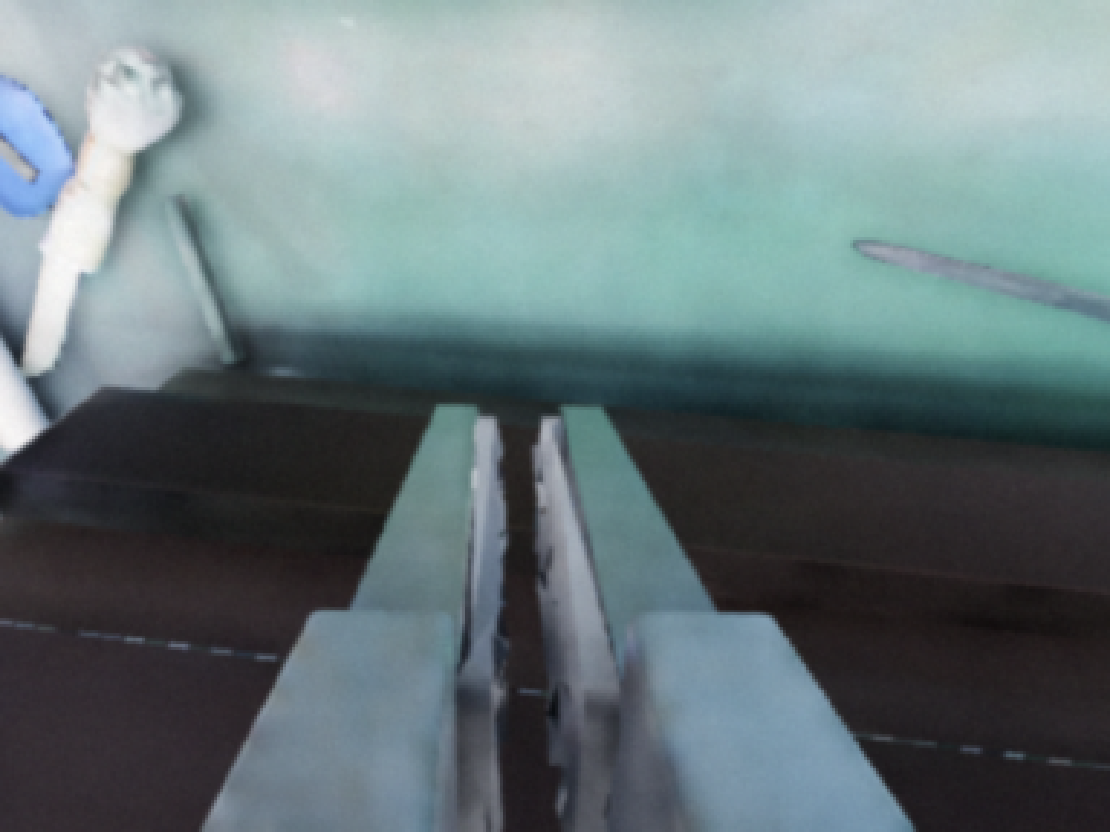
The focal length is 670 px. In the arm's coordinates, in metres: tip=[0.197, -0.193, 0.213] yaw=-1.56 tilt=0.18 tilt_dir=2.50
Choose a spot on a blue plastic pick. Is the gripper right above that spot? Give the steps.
Blue plastic pick: at (30, 125)
Where the gripper would land: (559, 202)
Offset right in the picture: about -0.148 m
Offset up in the picture: about 0.018 m
Picture right, in the arm's axes = (cos(yaw), sin(yaw)) = (cos(-1.56), sin(-1.56)) = (0.011, -1.000)
Picture up, in the arm's axes = (-sin(yaw), cos(yaw)) = (1.000, 0.011)
Move = offset right * picture right + offset up * picture up = -0.148 * (0.011, -1.000) + 0.018 * (1.000, 0.011) = (0.016, 0.148) m
New position = tip + move = (0.197, -0.193) + (0.016, 0.148) = (0.213, -0.045) m
Distance to move = sqrt(0.016^2 + 0.148^2) = 0.149 m
Lined up (within 0.02 m)? 0.149 >= 0.02, so no
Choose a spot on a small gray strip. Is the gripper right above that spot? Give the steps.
Small gray strip: at (30, 169)
Where the gripper would land: (559, 202)
Offset right in the picture: about -0.151 m
Offset up in the picture: about 0.006 m
Picture right, in the arm's axes = (cos(yaw), sin(yaw)) = (cos(-1.56), sin(-1.56)) = (0.011, -1.000)
Picture up, in the arm's axes = (-sin(yaw), cos(yaw)) = (1.000, 0.011)
Move = offset right * picture right + offset up * picture up = -0.151 * (0.011, -1.000) + 0.006 * (1.000, 0.011) = (0.004, 0.151) m
New position = tip + move = (0.197, -0.193) + (0.004, 0.151) = (0.201, -0.042) m
Distance to move = sqrt(0.004^2 + 0.151^2) = 0.151 m
Lined up (within 0.02 m)? 0.151 >= 0.02, so no
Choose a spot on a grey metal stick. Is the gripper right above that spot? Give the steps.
Grey metal stick: at (920, 261)
Where the gripper would land: (559, 202)
Offset right in the picture: about 0.094 m
Offset up in the picture: about -0.011 m
Picture right, in the arm's axes = (cos(yaw), sin(yaw)) = (cos(-1.56), sin(-1.56)) = (0.011, -1.000)
Picture up, in the arm's axes = (-sin(yaw), cos(yaw)) = (1.000, 0.011)
Move = offset right * picture right + offset up * picture up = 0.094 * (0.011, -1.000) + (-0.011) * (1.000, 0.011) = (-0.010, -0.094) m
New position = tip + move = (0.197, -0.193) + (-0.010, -0.094) = (0.187, -0.287) m
Distance to move = sqrt((-0.010)^2 + (-0.094)^2) = 0.095 m
Lined up (within 0.02 m)? 0.095 >= 0.02, so no
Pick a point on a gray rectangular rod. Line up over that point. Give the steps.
Gray rectangular rod: at (226, 345)
Where the gripper would land: (559, 202)
Offset right in the picture: about -0.102 m
Offset up in the picture: about -0.046 m
Picture right, in the arm's axes = (cos(yaw), sin(yaw)) = (cos(-1.56), sin(-1.56)) = (0.011, -1.000)
Picture up, in the arm's axes = (-sin(yaw), cos(yaw)) = (1.000, 0.011)
Move = offset right * picture right + offset up * picture up = -0.102 * (0.011, -1.000) + (-0.046) * (1.000, 0.011) = (-0.047, 0.101) m
New position = tip + move = (0.197, -0.193) + (-0.047, 0.101) = (0.150, -0.092) m
Distance to move = sqrt((-0.047)^2 + 0.101^2) = 0.111 m
Lined up to begin with (within 0.02 m)? 0.111 >= 0.02, so no
